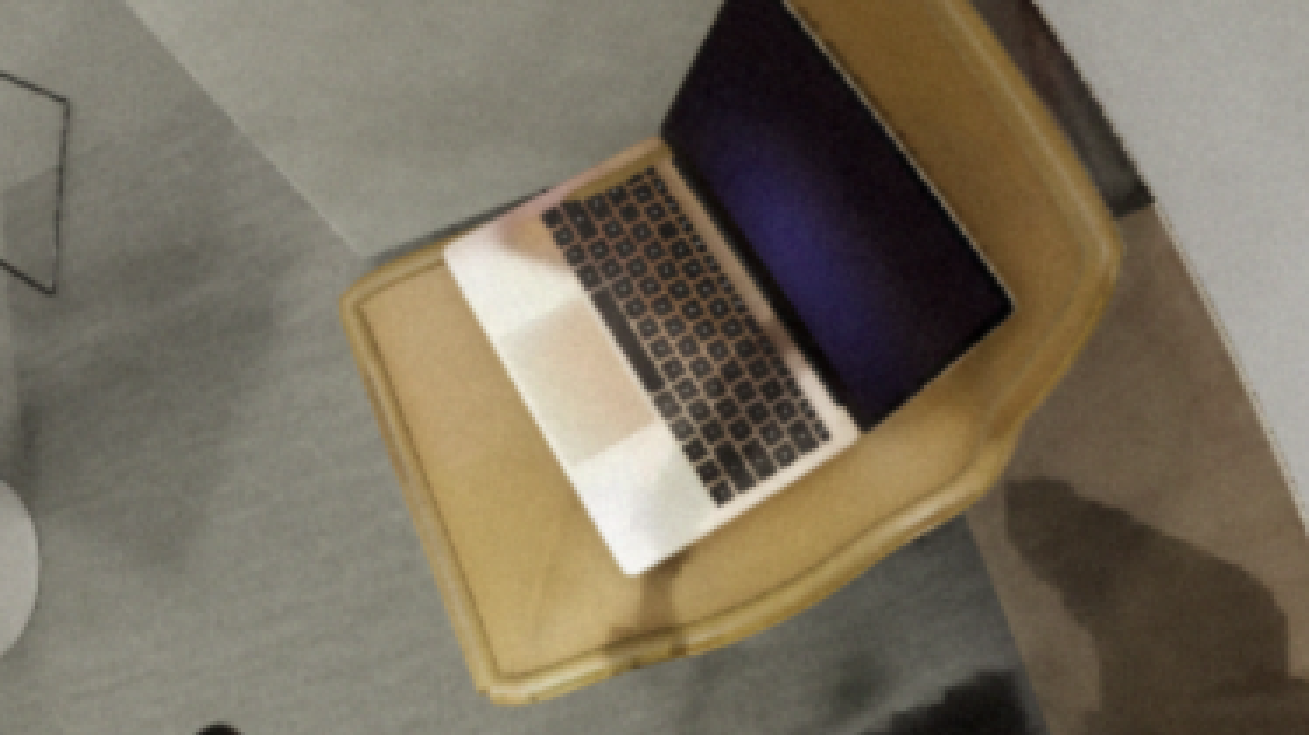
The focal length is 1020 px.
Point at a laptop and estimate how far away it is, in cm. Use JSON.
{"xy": [810, 264], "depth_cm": 74.3}
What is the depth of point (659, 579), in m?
0.736
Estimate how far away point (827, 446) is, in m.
0.751
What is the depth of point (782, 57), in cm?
69.4
